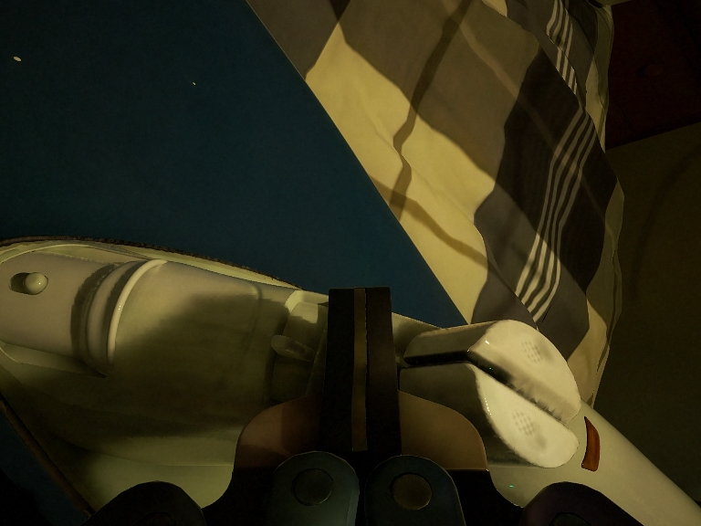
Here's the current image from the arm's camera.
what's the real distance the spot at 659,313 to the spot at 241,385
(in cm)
Somewhere around 186.9 centimeters.

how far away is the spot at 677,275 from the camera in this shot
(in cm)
I'd estimate 179.3 centimeters.

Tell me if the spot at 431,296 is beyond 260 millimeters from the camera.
Yep

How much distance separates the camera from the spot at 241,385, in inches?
Depth: 5.1 inches.

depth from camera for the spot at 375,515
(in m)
Estimated at 0.077 meters.

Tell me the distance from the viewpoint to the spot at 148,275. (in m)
Around 0.142 meters.

